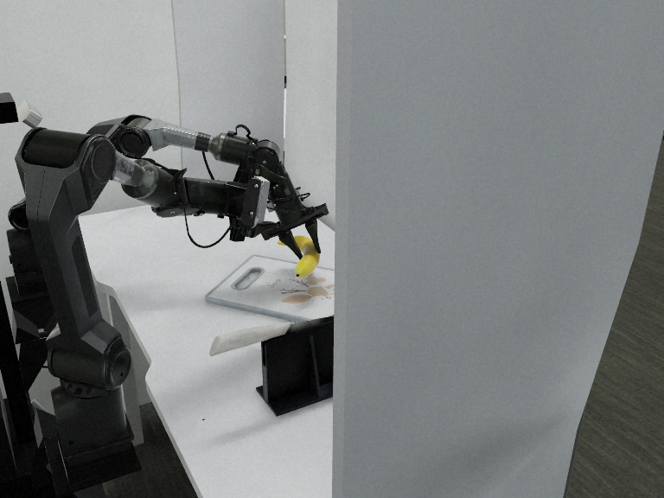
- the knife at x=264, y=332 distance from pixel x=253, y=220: 18 cm
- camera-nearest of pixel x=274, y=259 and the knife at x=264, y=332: the knife at x=264, y=332
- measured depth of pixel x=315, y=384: 111 cm
